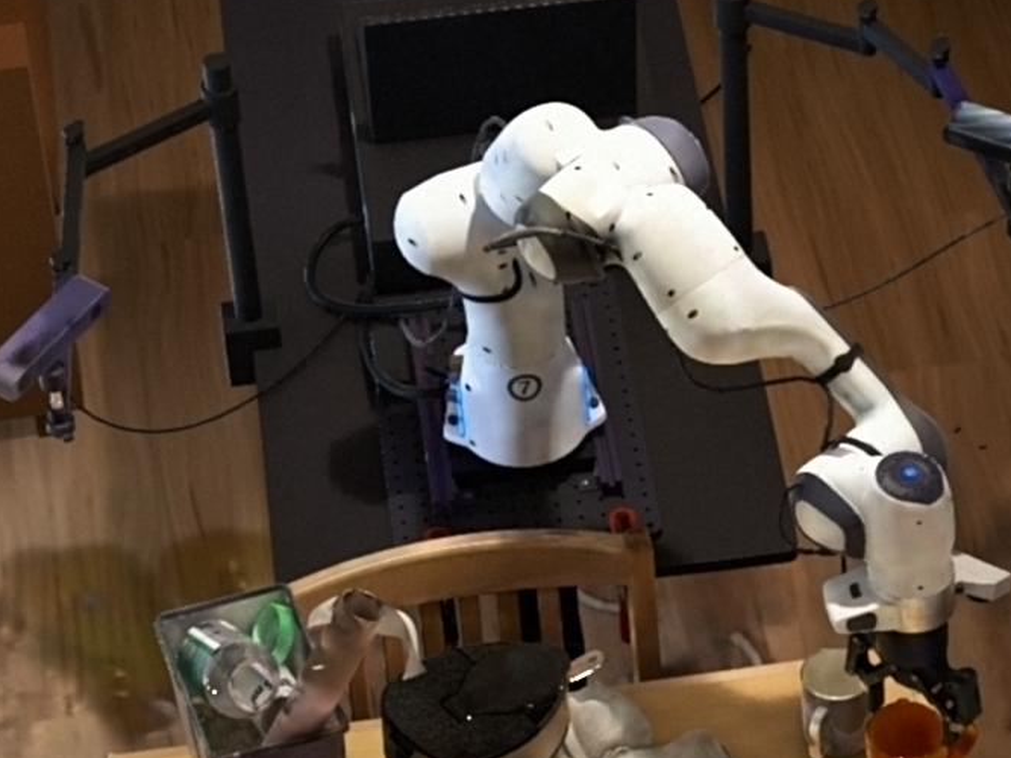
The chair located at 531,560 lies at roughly 495 cm from the camera.
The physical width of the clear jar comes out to 8 cm.
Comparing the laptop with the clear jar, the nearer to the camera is the clear jar.
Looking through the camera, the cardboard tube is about 438 cm away.
